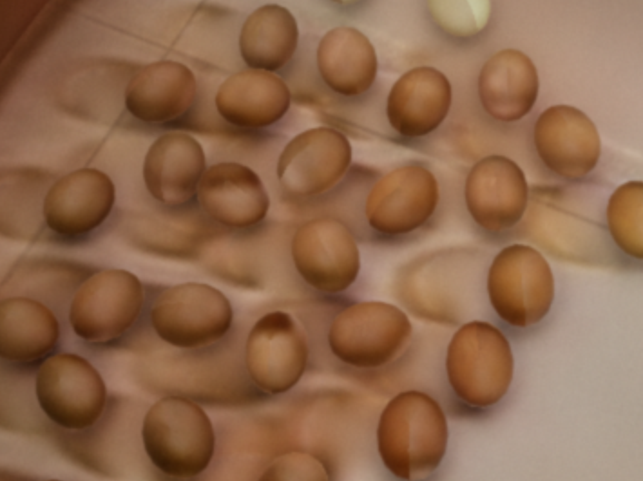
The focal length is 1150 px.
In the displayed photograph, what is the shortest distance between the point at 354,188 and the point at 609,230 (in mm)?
178

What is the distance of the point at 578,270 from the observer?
2.448 feet

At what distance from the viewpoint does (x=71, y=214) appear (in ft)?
2.580

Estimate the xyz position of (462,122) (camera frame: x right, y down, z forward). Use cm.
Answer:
(10.0, -8.4, 81.0)

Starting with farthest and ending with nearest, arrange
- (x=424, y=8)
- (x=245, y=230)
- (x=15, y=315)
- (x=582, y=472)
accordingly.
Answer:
(x=424, y=8), (x=245, y=230), (x=15, y=315), (x=582, y=472)

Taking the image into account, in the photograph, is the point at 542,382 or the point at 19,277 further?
the point at 19,277

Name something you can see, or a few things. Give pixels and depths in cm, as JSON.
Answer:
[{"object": "brown egg", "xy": [424, 438], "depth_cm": 67.1}]

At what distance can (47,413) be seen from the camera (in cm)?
73.0

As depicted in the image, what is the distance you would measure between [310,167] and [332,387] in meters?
0.147

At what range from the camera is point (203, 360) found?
2.498ft

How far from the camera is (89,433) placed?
2.467ft

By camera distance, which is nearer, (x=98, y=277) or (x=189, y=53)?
(x=98, y=277)

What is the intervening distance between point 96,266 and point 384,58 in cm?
25.5

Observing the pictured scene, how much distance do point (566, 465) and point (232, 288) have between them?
9.80 inches

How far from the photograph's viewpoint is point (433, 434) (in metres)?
0.674

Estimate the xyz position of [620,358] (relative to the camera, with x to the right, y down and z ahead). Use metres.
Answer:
(0.187, 0.074, 0.715)

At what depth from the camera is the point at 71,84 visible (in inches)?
34.63

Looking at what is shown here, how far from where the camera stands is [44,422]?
761 millimetres
